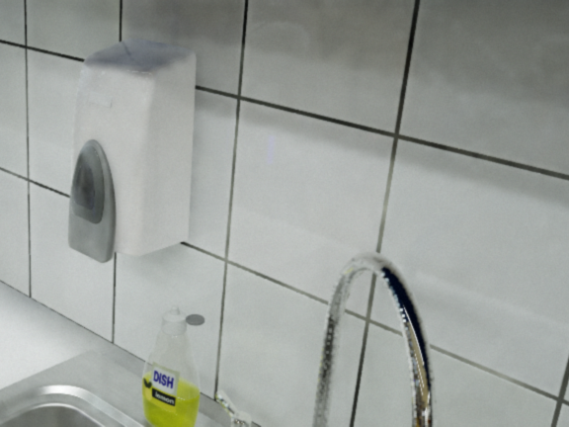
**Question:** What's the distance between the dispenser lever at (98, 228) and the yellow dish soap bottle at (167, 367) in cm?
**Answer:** Roughly 18.1 centimetres.

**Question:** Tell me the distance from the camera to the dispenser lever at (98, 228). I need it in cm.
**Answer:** Roughly 83.7 centimetres.

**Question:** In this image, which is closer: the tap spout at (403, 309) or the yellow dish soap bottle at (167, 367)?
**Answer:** The tap spout.

